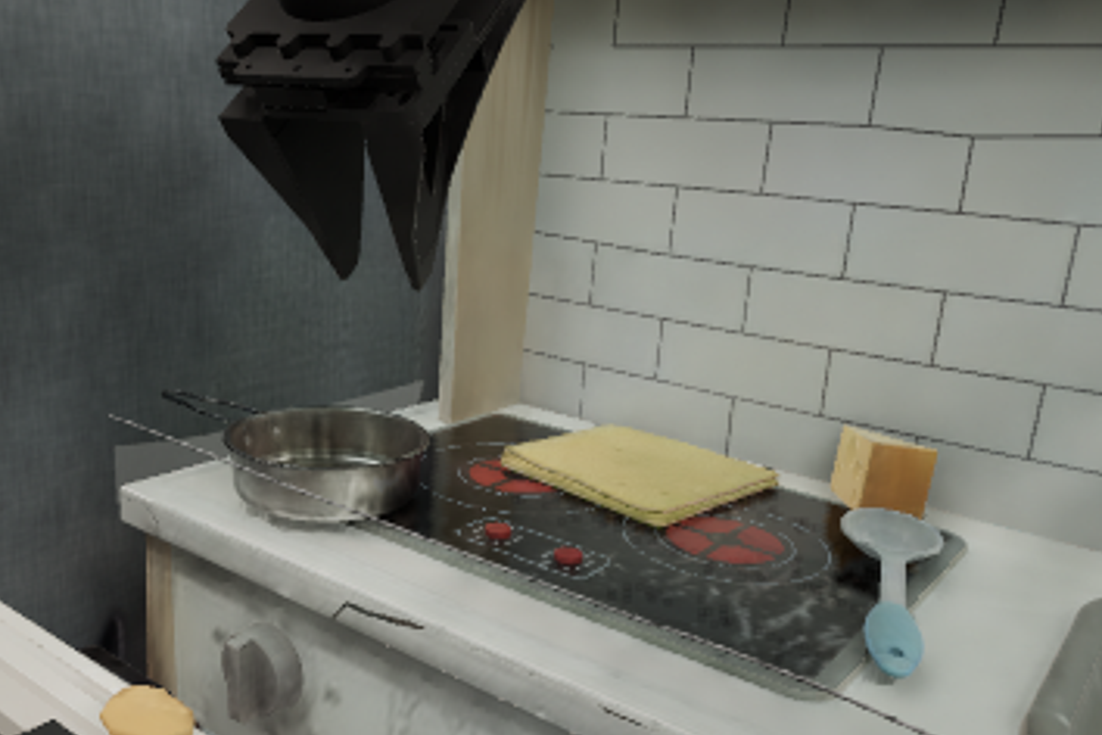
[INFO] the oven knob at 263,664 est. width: 0.034 metres
